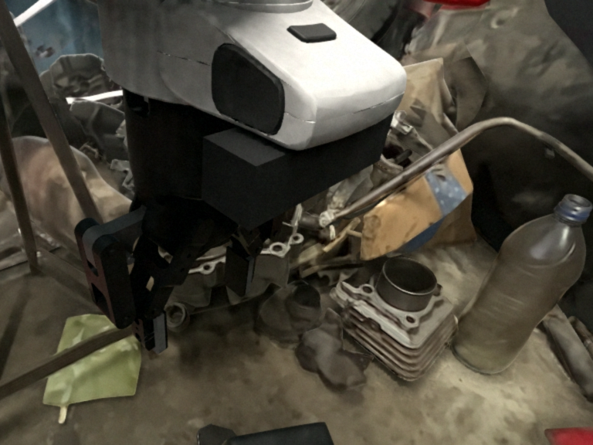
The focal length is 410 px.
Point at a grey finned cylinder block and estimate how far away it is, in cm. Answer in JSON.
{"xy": [420, 333], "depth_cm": 53.4}
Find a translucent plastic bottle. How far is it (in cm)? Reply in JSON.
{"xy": [527, 272], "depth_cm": 46.4}
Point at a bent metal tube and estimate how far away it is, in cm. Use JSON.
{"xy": [390, 185], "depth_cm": 52.4}
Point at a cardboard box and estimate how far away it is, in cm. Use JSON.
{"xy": [411, 207], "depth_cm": 56.2}
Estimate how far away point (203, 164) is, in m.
0.142
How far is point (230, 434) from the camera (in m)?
0.463
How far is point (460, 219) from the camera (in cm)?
76.0
